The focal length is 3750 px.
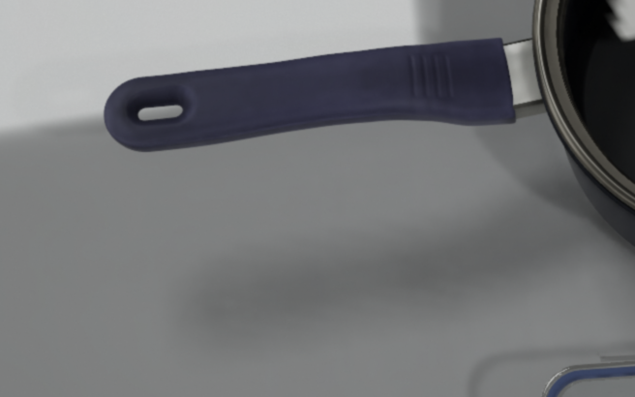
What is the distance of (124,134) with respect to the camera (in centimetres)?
143.5

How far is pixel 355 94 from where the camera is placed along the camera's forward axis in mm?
1433

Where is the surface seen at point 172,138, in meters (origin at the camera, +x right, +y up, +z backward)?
(-0.055, 0.023, -1.434)

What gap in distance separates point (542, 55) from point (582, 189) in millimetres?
84

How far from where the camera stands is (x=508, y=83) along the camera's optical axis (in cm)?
145.0

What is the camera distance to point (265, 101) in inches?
56.47

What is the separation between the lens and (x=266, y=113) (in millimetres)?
1433

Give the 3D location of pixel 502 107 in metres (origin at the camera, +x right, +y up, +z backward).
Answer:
(0.072, 0.035, -1.447)

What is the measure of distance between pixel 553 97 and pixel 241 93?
0.119 meters

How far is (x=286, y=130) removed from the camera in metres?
1.439

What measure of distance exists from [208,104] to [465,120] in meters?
0.099

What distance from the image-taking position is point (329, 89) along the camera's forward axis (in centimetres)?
143.4

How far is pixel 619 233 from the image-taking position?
1.492m

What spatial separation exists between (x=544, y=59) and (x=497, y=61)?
0.94 inches

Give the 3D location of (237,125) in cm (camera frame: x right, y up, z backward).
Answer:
(-3.1, 2.8, -143.3)

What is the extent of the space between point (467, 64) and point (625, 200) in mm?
85

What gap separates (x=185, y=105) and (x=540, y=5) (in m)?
0.142

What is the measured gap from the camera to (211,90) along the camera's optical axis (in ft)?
4.715
